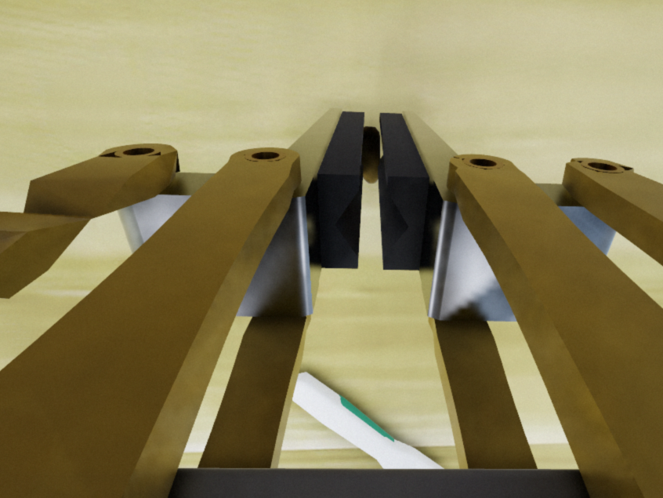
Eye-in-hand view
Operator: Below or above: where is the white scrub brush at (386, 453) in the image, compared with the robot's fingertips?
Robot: below
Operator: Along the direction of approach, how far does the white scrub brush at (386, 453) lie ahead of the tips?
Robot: 0.009 m
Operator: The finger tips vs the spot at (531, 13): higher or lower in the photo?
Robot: lower
